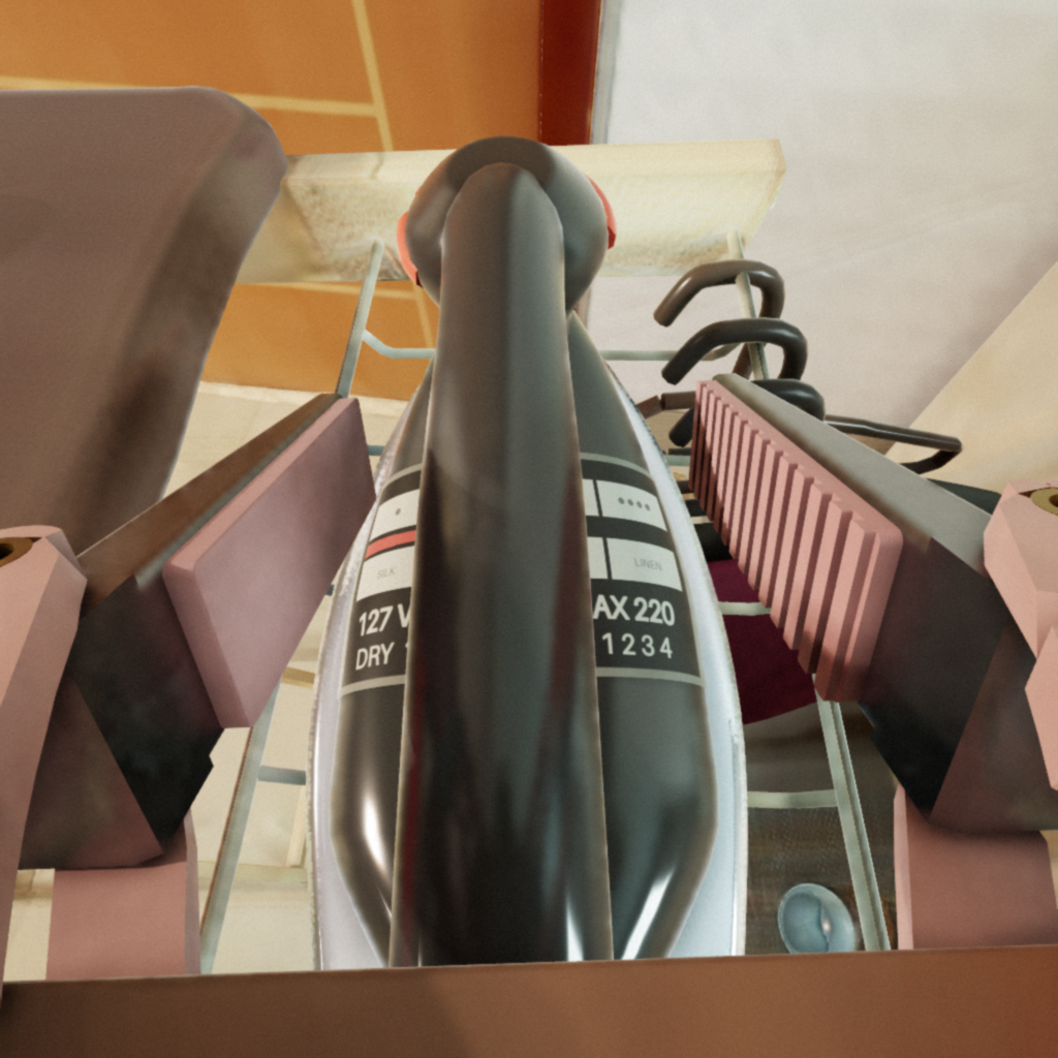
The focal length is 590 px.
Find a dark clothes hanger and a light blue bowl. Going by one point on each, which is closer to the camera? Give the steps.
Dark clothes hanger: pixel (694, 280), depth ~ 24.4 cm
Light blue bowl: pixel (801, 925), depth ~ 87.8 cm
Compare the depths: 24.4 < 87.8
Closer: dark clothes hanger
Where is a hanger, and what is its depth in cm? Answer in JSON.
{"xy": [702, 343], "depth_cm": 21.9}
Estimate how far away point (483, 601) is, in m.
0.07
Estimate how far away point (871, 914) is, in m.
0.14
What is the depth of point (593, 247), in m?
0.13
